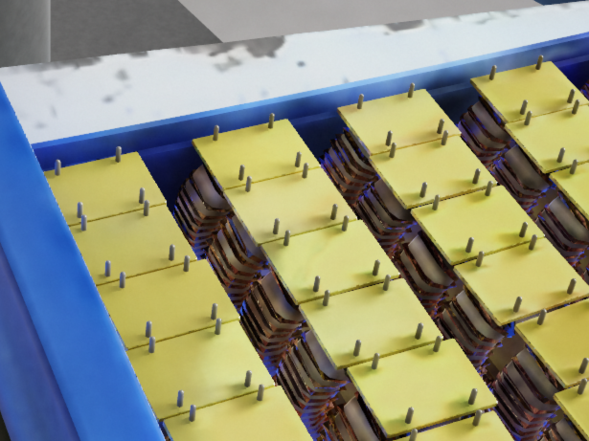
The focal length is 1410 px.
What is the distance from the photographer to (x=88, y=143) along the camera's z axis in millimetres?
313

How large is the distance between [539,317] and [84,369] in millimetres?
110

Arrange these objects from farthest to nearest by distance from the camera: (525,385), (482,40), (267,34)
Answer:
(267,34) → (482,40) → (525,385)

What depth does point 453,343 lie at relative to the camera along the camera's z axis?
0.287 m

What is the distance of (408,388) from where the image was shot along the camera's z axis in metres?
0.277

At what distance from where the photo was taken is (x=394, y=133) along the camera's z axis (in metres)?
0.334

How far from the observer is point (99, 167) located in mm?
313

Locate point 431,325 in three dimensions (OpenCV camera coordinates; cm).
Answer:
(2.8, 2.2, 29.0)

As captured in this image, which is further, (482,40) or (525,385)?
(482,40)

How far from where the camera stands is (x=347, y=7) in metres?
1.725

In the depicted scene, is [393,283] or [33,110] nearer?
[393,283]

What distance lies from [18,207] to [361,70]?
0.187 m

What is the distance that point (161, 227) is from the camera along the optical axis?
0.301 metres

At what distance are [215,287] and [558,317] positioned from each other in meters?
0.072

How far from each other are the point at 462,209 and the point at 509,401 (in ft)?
0.153

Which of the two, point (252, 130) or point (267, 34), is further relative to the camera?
point (267, 34)

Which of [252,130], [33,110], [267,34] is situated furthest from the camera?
[267,34]

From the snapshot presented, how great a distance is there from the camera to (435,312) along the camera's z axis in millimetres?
319

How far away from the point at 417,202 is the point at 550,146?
4.1 cm

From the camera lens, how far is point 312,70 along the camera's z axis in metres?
0.411

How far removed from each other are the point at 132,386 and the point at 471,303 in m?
0.106

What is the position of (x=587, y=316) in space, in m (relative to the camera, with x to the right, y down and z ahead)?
(0.061, 0.020, 0.297)

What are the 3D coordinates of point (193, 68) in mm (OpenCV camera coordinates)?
(-29, -44, 405)
